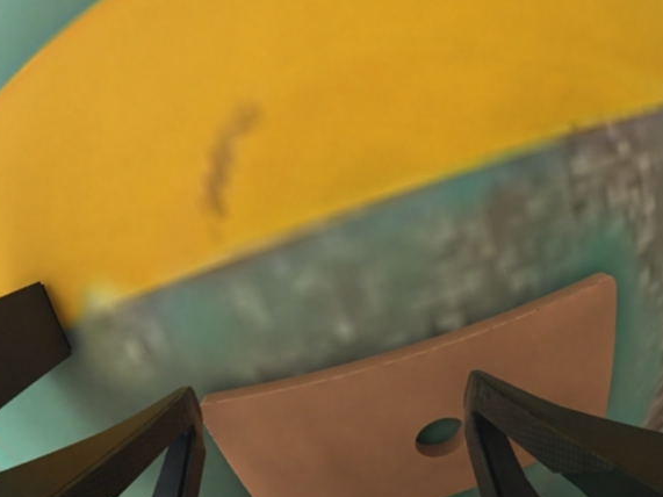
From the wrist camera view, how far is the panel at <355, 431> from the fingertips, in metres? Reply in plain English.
About 0.055 m straight-line.
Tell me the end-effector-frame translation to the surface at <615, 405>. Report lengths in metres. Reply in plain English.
That's 0.183 m to the right, 0.071 m down and 0.027 m forward.
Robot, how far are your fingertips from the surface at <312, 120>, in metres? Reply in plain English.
Close to 0.097 m.
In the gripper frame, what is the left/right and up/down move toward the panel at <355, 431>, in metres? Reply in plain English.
To center the panel at <355, 431> on the tool axis, the gripper moves 0.012 m to the right and 0.046 m down.
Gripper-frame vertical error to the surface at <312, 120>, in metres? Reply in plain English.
The TCP, moving up or down in gripper coordinates to center on the surface at <312, 120>, needs to go 0.079 m up.
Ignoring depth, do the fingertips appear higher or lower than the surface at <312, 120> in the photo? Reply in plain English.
The fingertips are lower in the photo.
